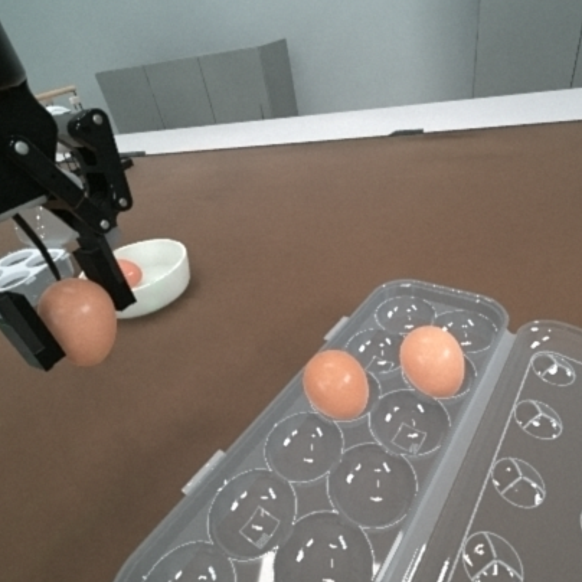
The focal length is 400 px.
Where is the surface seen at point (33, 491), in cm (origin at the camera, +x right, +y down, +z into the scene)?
(-17.6, 13.8, 28.3)

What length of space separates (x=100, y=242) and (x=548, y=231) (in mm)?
441

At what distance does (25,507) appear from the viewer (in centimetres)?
27.4

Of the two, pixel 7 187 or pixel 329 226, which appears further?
pixel 329 226

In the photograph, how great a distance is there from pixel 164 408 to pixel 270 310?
0.136 meters

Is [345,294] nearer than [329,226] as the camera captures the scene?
Yes

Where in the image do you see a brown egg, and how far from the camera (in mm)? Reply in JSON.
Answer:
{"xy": [77, 307], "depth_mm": 237}

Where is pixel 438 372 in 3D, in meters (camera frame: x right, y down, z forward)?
(0.094, 0.052, 0.246)

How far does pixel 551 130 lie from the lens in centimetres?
69.7

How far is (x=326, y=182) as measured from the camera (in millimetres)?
680

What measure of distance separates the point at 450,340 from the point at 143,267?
39.7 centimetres

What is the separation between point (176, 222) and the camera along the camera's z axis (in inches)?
25.54

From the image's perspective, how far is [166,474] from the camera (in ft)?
0.895

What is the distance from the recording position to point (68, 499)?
27.3 cm

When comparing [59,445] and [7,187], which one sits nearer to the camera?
[7,187]

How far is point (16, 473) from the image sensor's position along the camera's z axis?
0.300 metres

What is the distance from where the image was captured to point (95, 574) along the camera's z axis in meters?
0.229

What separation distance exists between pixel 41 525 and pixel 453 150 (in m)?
0.741
